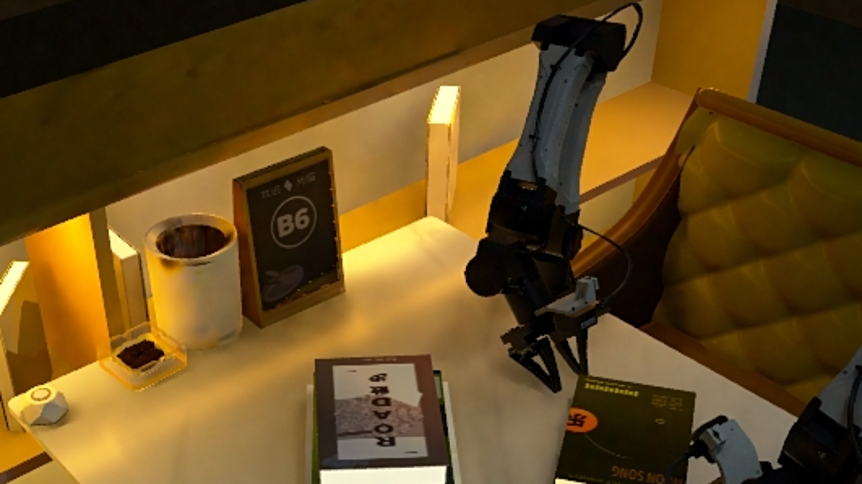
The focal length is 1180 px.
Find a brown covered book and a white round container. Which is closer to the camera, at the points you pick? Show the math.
Brown covered book: at (393, 431), depth ≈ 141.1 cm
White round container: at (177, 246), depth ≈ 173.9 cm
Comparison: 141.1 < 173.9
Closer to the camera: brown covered book
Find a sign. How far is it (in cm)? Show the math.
Position in the image: (278, 195)
Opposite edges: (280, 162), (295, 315)
Span in the image = sqrt((295 - 280)^2 + (315 - 162)^2) = 154 px
Real span ≈ 23.7 cm
Depth = focal length * real span / span in the image = 1180 * 23.7 / 154 = 181.6 cm
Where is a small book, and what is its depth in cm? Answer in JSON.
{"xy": [23, 367], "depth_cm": 176.2}
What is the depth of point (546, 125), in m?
1.535
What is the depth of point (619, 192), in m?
2.806
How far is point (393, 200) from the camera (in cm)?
229.3
